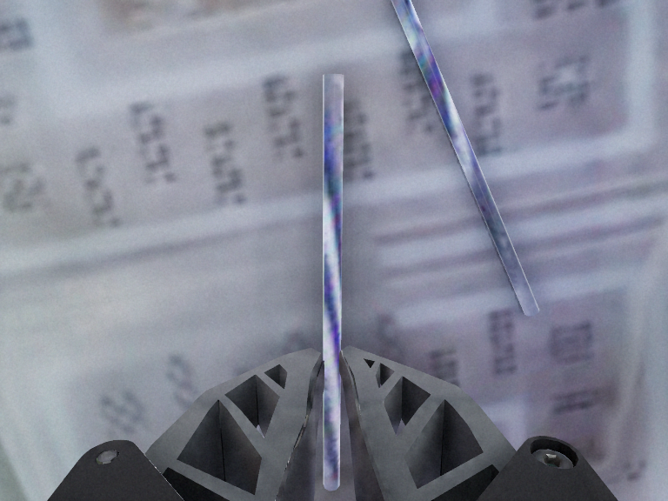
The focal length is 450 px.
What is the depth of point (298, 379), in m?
0.096
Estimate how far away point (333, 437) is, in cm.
12.5
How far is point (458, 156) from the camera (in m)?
0.136
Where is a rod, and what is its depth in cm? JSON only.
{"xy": [337, 98], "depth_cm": 10.3}
